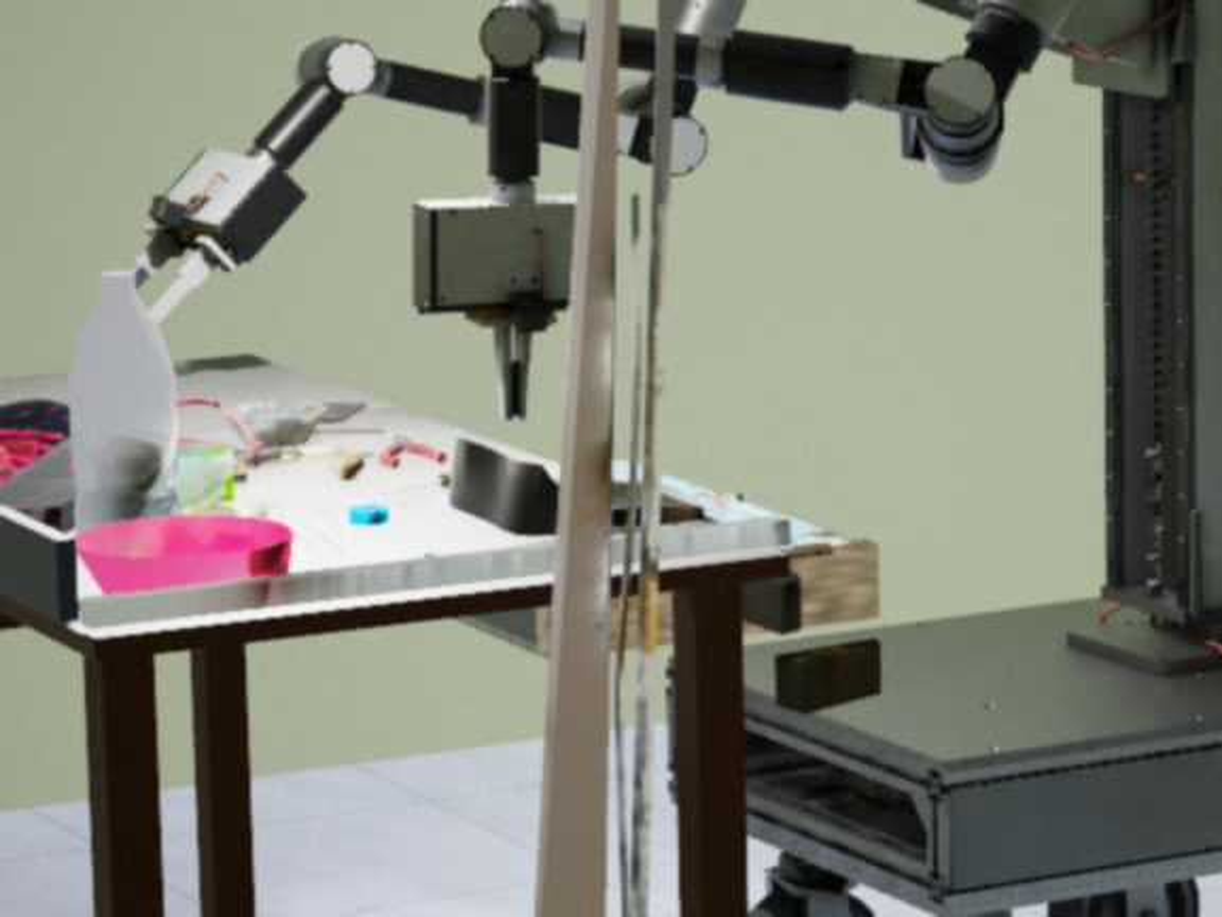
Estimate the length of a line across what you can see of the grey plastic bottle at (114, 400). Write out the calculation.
Actual size ≈ 8.0 cm
Edges: (70, 403), (175, 398)
Size in pixels = √((175 − 70)² + (403 − 398)²) = 105 px
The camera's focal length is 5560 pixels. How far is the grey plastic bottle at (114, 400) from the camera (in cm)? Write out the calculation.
Depth = focal length × actual size ÷ size in pixels = 5560 × 8.0 ÷ 105 = 423.6 cm
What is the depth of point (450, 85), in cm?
515.0
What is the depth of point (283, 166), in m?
5.07
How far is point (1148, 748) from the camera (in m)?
4.83
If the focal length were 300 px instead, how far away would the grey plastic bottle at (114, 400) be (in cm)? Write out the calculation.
Depth = focal length × actual size ÷ size in pixels = 300 × 8.0 ÷ 105 = 22.9 cm
